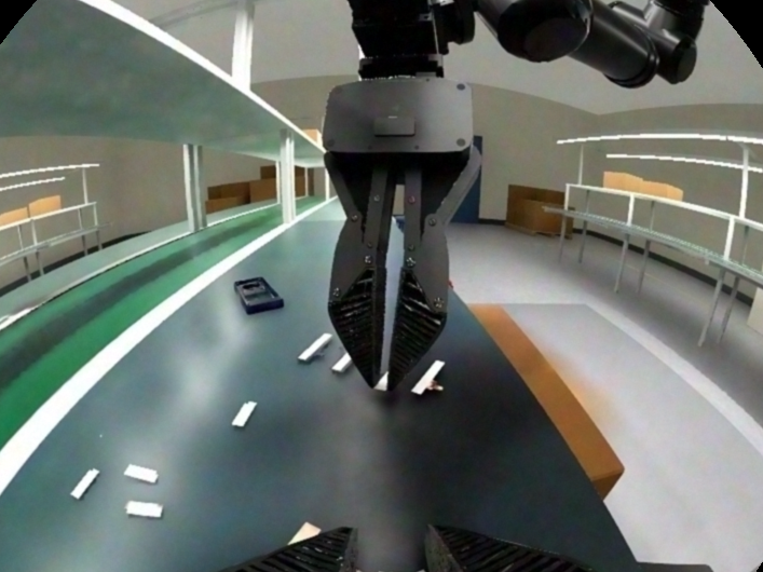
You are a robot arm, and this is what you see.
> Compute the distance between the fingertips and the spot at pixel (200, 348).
239 millimeters
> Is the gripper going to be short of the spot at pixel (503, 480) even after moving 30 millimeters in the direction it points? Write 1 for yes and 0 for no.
1
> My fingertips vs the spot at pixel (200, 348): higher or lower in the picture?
lower
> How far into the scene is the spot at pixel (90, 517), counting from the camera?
90 millimeters
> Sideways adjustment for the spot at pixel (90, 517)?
left: 149 millimeters
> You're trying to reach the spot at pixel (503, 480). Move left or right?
right
